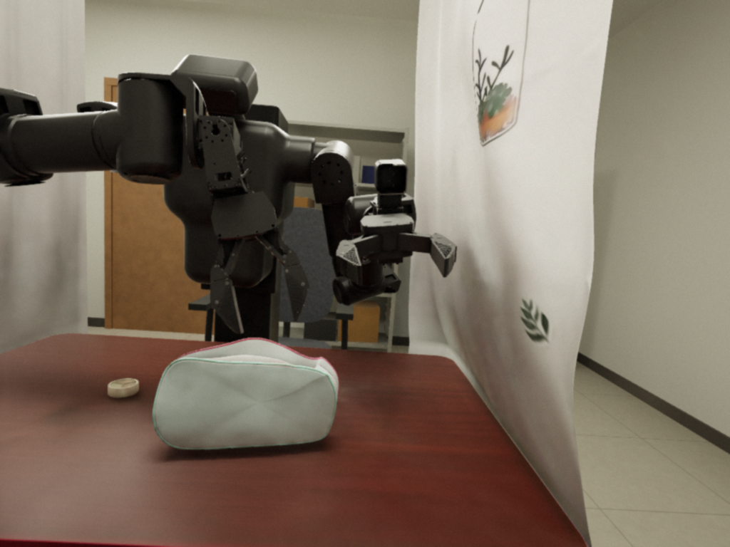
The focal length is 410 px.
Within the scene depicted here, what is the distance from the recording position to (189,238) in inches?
35.16

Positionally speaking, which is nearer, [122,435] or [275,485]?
[275,485]

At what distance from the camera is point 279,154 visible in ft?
2.788

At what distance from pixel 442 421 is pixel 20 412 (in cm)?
63.4

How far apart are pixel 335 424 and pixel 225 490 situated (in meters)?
0.202

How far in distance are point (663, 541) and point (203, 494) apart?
5.767ft

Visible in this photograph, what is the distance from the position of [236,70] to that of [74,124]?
13.98 inches

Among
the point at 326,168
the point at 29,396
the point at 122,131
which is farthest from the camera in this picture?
the point at 326,168

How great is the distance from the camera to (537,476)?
1.720 feet

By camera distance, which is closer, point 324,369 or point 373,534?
point 373,534

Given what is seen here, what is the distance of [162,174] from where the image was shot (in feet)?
1.743

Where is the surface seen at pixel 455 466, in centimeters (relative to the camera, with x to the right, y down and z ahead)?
(11.9, 25.4, 53.3)

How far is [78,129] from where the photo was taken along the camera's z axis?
50.6 cm

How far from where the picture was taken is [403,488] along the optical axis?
48.2 cm

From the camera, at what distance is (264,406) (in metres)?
0.509

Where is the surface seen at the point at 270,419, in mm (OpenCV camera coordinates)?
(-120, 186, 514)

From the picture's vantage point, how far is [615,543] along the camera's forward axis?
142.8cm

